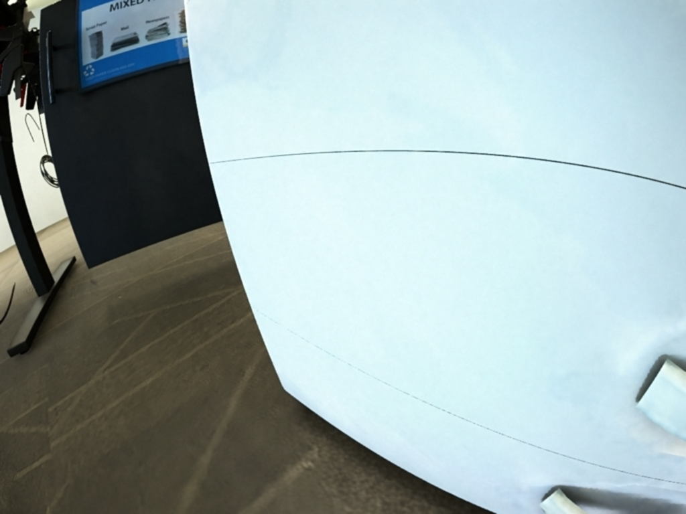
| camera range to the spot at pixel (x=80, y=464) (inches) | 7 |
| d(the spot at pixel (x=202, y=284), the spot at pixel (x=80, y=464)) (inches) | 16 |
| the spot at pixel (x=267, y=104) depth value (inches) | 4 |
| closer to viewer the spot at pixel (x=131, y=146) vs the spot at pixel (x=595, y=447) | spot at pixel (x=595, y=447) |
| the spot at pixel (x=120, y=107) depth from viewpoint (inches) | 16 |
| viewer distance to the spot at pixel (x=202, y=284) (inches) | 21 |
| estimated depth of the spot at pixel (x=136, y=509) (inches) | 6 |
